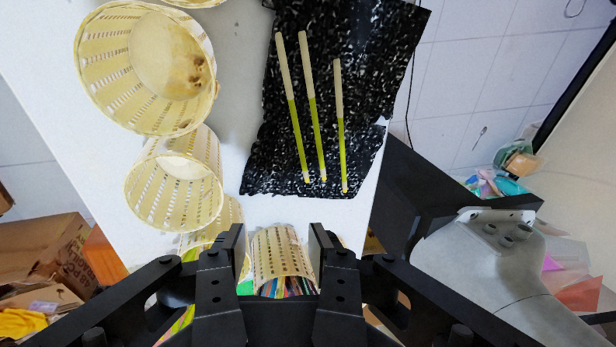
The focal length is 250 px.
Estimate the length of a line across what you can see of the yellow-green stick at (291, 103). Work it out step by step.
Actual size ≈ 17.3 cm
Edges: (277, 31), (307, 182)
Size in pixels = √((307 − 277)² + (182 − 31)²) = 154 px
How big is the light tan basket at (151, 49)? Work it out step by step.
Actual size ≈ 8.3 cm
Edges: (132, 133), (159, 5)
Size in pixels = √((159 − 132)² + (133 − 5)²) = 131 px
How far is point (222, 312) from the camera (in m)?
0.068
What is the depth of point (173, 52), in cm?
24.1
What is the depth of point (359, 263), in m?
0.113
